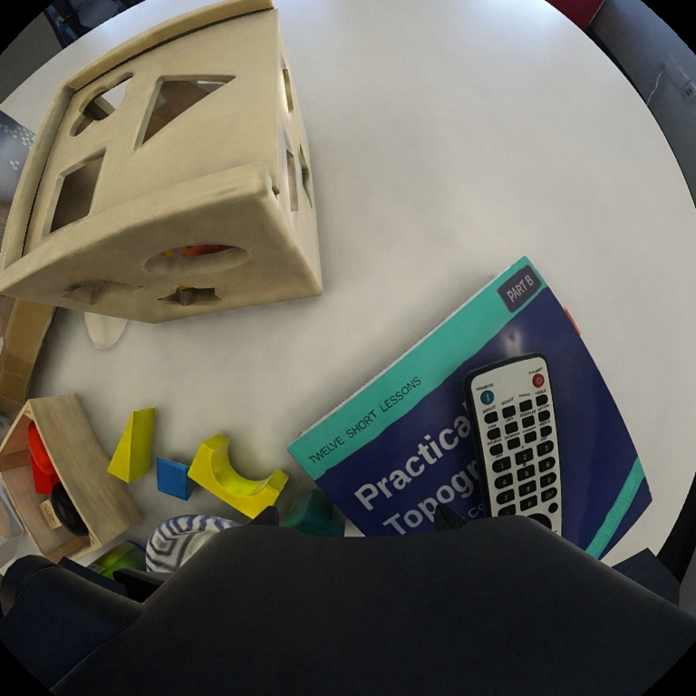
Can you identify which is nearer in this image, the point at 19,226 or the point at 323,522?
the point at 19,226

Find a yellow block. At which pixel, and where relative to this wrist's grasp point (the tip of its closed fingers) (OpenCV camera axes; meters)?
(251, 500), offset (-0.066, 0.021, 0.049)

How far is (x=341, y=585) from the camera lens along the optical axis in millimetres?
20

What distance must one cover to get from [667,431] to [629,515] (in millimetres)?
126

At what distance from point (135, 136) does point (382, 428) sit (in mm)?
184

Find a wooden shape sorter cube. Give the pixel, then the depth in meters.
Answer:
(108,170), 0.085 meters

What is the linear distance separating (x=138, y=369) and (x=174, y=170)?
19.0cm

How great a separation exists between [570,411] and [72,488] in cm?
35.6

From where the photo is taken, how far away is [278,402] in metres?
0.21

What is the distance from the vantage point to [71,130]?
0.09 m

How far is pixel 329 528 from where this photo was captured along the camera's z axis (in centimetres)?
15.8

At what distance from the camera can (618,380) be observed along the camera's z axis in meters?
0.20

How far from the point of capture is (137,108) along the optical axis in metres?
0.09

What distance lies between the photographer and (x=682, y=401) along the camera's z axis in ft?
0.65

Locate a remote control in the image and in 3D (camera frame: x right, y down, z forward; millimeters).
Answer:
(526, 420), at (92, 37, 140)

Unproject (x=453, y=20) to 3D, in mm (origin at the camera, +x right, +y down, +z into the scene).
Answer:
(133, -412, 221)

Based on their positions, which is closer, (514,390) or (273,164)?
(273,164)

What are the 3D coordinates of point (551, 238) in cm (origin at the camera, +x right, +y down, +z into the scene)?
(16.7, -8.9, 20.8)

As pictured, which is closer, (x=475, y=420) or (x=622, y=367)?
(x=475, y=420)

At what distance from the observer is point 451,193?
212 millimetres
